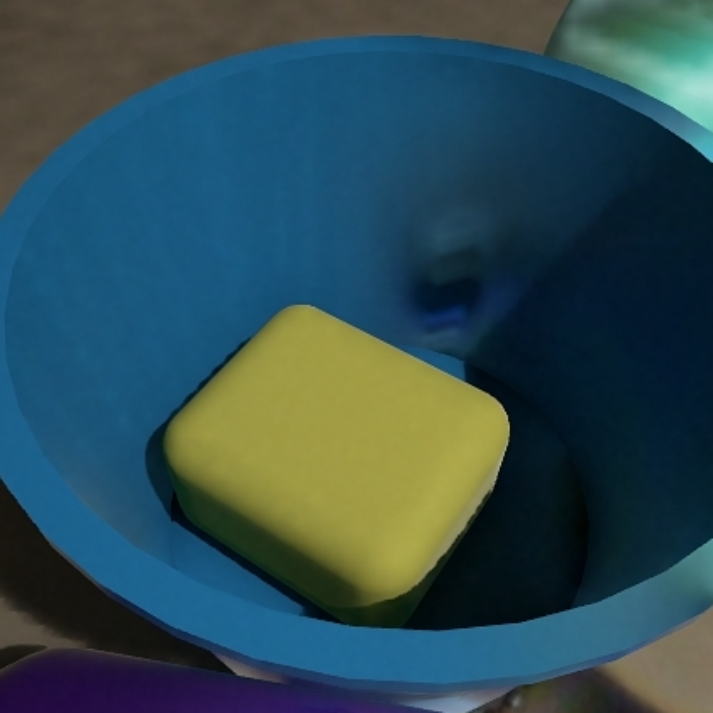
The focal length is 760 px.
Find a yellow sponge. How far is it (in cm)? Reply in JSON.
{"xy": [337, 447], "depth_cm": 19.9}
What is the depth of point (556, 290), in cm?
23.6
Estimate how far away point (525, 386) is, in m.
0.27
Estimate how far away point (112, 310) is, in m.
0.20
